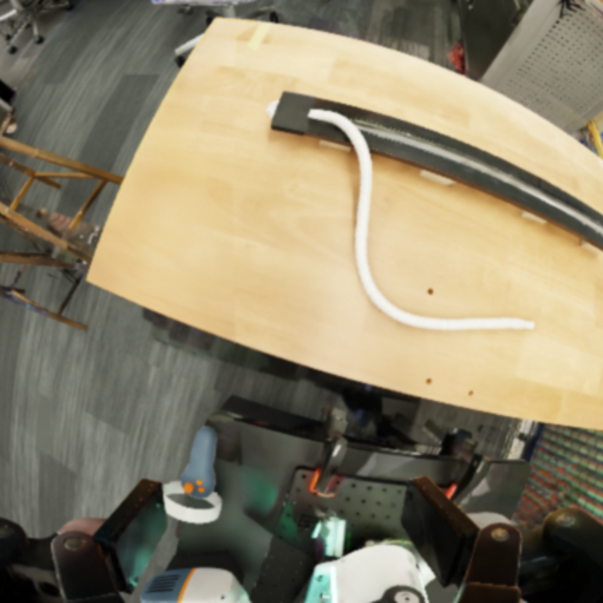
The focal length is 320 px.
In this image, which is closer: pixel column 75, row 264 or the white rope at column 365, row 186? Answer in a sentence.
Pixel column 75, row 264 and the white rope at column 365, row 186 differ in depth, and the closer of them is the white rope at column 365, row 186.
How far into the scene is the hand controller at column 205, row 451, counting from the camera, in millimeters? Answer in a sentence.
Seen from the camera, the hand controller at column 205, row 451 lies at a depth of 398 millimetres.
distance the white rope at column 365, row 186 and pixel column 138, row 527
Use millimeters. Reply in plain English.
Straight-line distance, the white rope at column 365, row 186 to pixel column 138, row 527: 420 millimetres.
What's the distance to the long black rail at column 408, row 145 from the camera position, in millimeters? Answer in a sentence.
The scene depth at the long black rail at column 408, row 145 is 395 millimetres.
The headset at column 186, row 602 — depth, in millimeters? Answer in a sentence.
From where the picture was taken, the headset at column 186, row 602 is about 281 millimetres away.
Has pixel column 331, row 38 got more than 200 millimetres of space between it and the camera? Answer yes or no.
Yes
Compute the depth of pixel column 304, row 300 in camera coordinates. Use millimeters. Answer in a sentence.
The camera is separated from pixel column 304, row 300 by 440 millimetres.
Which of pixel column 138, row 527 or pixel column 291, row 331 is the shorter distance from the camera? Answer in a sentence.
Between pixel column 291, row 331 and pixel column 138, row 527, the nearer to the camera turns out to be pixel column 138, row 527.
